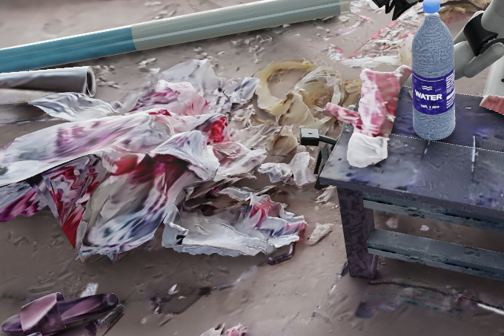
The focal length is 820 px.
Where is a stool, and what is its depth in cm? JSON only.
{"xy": [461, 179], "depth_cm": 146.2}
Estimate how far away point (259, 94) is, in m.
2.212
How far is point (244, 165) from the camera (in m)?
1.973
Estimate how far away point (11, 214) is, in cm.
204.5
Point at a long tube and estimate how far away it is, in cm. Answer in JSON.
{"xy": [215, 21], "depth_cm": 242.0}
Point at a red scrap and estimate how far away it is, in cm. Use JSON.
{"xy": [382, 104], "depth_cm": 161.8}
